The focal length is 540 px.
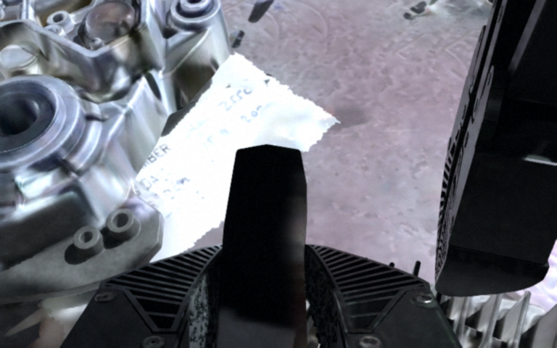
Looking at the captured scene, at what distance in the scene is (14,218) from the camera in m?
0.224

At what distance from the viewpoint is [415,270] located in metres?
0.216

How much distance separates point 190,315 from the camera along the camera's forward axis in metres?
0.130

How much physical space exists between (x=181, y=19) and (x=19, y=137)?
0.108 m

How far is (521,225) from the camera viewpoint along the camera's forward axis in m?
0.147

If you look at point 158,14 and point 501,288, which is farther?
point 158,14

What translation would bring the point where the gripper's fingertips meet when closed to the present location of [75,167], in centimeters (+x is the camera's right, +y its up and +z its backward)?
(-8.5, 3.3, -4.9)

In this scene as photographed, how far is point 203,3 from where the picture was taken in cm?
29.0

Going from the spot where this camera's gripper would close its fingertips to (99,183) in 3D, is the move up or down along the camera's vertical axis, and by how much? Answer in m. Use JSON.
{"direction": "up", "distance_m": 0.026}

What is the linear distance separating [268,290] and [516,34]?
96 millimetres

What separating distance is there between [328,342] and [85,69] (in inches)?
7.20

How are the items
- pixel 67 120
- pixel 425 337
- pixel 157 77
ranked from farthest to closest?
pixel 157 77, pixel 67 120, pixel 425 337

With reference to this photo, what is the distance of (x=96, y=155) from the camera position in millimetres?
238

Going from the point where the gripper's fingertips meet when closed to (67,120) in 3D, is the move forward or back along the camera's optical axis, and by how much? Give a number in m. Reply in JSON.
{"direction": "forward", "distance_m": 0.051}

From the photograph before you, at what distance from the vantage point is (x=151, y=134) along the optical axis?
27.8 centimetres

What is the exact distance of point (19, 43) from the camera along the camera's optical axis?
26.7 centimetres

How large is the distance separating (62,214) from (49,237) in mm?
16

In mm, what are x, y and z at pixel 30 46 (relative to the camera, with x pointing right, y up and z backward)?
(-123, 63, -265)

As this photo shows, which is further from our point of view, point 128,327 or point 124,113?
point 124,113

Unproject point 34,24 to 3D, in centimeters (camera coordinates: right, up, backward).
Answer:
(-11.9, 7.3, -26.1)

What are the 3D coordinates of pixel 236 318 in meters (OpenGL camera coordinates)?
(-0.012, -0.040, -0.147)

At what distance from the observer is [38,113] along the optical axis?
239mm

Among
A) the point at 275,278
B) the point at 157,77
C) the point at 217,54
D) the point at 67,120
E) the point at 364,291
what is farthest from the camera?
the point at 217,54

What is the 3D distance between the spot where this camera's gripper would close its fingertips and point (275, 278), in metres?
0.028

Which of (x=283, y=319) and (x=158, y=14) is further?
(x=158, y=14)

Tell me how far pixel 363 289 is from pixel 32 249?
0.172m

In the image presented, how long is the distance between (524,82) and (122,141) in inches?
7.15
